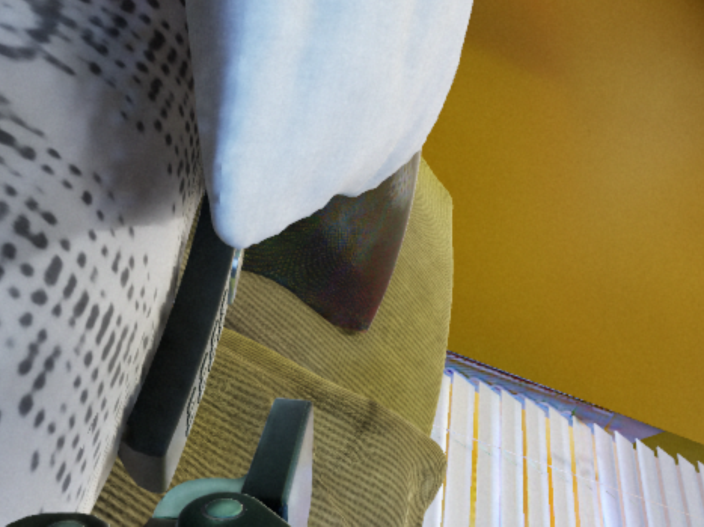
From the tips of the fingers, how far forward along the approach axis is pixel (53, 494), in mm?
approx. 46 millimeters
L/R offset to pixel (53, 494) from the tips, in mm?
left by 119 millimeters
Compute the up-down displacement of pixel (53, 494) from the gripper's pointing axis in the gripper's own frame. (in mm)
down by 42 millimeters
